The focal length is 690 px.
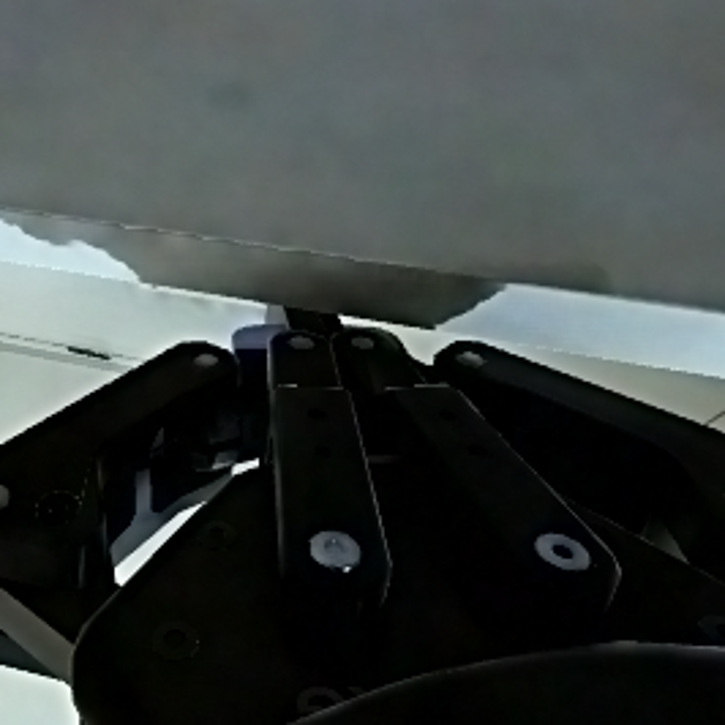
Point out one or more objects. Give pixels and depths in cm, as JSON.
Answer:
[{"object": "open cabinet door", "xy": [331, 132], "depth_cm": 15.3}]

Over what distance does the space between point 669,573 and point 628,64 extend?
12.3 centimetres

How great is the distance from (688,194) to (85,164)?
0.391ft

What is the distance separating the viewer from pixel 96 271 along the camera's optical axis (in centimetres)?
14.3

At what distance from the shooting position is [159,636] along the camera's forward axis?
72 millimetres

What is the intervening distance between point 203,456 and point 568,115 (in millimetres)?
107

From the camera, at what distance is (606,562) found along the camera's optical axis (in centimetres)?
8.7

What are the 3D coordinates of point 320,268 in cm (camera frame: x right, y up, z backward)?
(-1.1, 1.8, -13.5)

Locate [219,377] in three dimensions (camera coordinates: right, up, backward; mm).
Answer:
(-26, -2, -116)

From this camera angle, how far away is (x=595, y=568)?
8.6 cm

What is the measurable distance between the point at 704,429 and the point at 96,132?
12.8cm

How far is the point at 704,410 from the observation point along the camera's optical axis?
140.1cm

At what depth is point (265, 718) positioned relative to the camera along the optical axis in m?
0.068

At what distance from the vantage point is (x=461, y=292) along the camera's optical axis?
13.7 cm

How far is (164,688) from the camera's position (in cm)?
6.8
